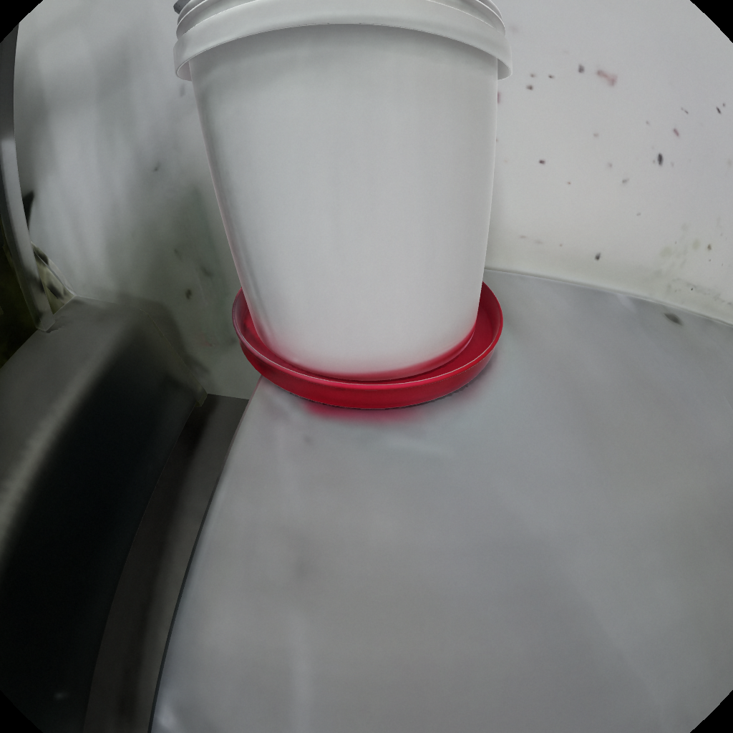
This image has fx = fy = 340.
The surface at (651, 395) is at a depth of 7.1in.
Comparing the surface at (575, 314) and the white plastic bucket at (380, 93), the smaller distance from the camera belongs to the white plastic bucket at (380, 93).
The surface at (279, 654) has a depth from the camera of 3.3in.
